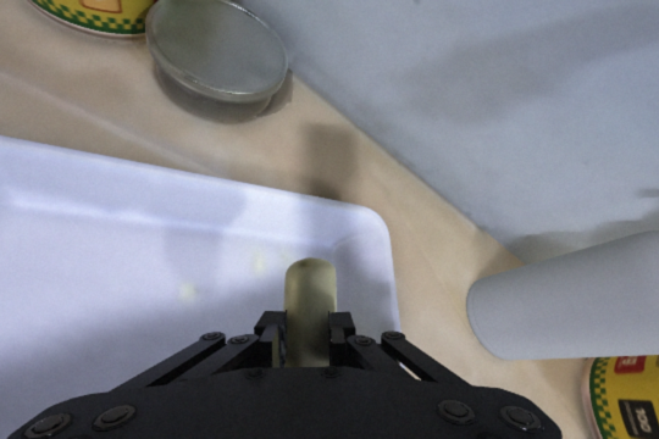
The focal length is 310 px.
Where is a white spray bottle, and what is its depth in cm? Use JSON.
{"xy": [655, 287], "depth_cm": 15.2}
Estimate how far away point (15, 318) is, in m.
0.141
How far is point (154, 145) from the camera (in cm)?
20.5
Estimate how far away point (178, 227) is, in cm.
18.6
